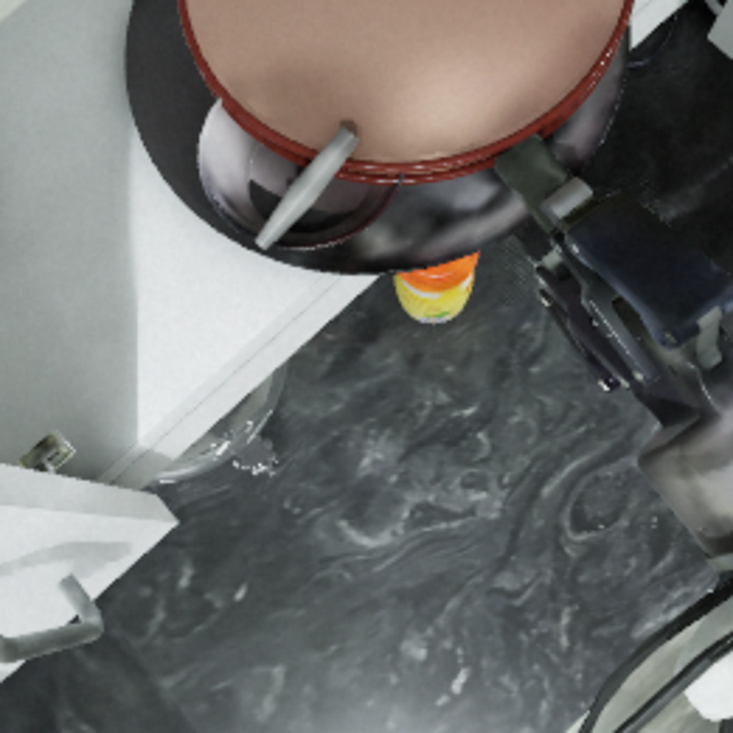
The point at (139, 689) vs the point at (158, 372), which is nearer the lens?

point at (158, 372)

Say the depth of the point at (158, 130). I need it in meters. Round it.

0.42

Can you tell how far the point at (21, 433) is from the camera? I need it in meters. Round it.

0.41

